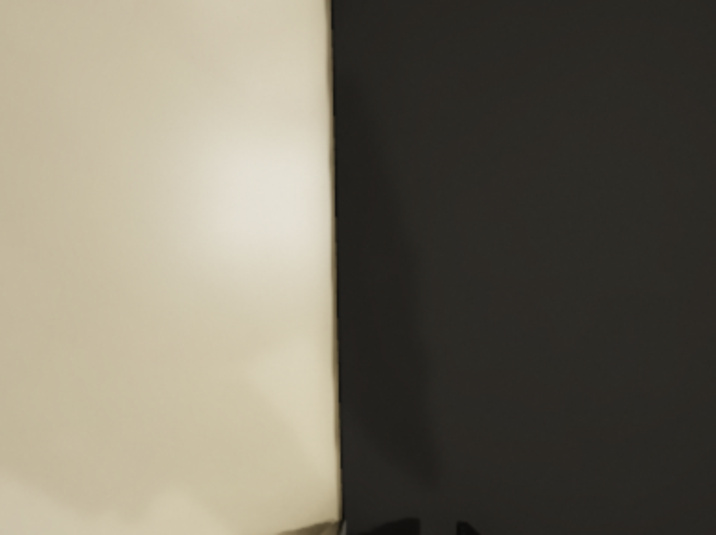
Operator: Which would the camera see as farther away: the spot at 619,67 or the spot at 694,528?
Robot: The spot at 694,528 is further.
Operator: Which would the camera see as farther away: the spot at 704,118 or the spot at 402,298?
Robot: The spot at 704,118 is further.
Operator: Which would the camera see as farther away: the spot at 634,216 or the spot at 422,359?
Robot: The spot at 634,216 is further.
